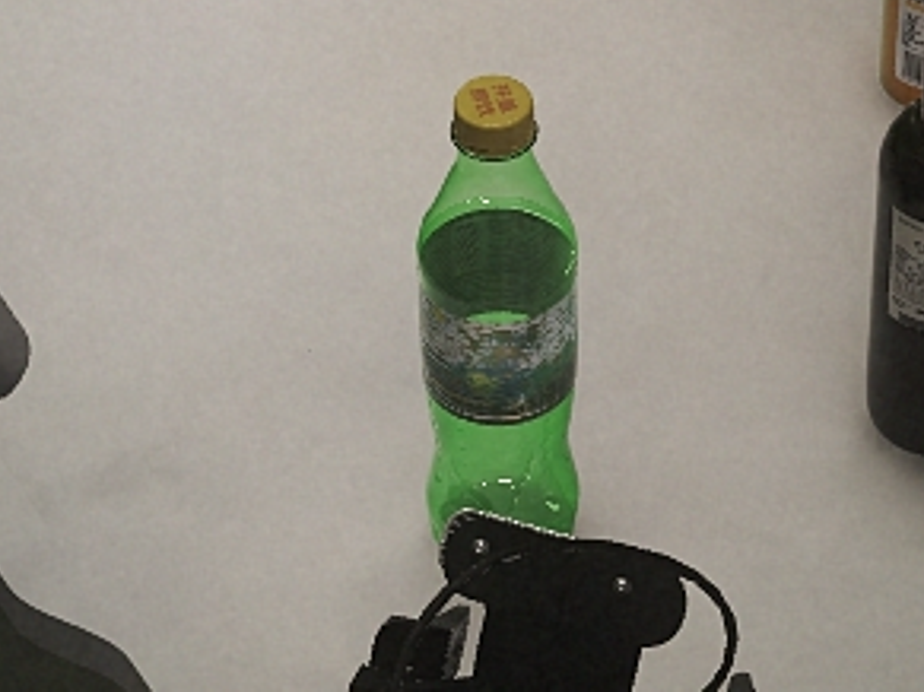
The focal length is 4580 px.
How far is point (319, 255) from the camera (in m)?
1.980
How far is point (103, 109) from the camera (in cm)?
204.8
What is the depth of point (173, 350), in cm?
194.2
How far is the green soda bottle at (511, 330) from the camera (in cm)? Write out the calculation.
Actual size ≈ 6.1 cm
Opposite edges: (419, 332), (577, 330)
Size in pixels = √((577 − 419)² + (332 − 330)²) = 158 px
Distance from the camera = focal length × actual size ÷ size in pixels = 4580 × 6.1 ÷ 158 = 176.8 cm
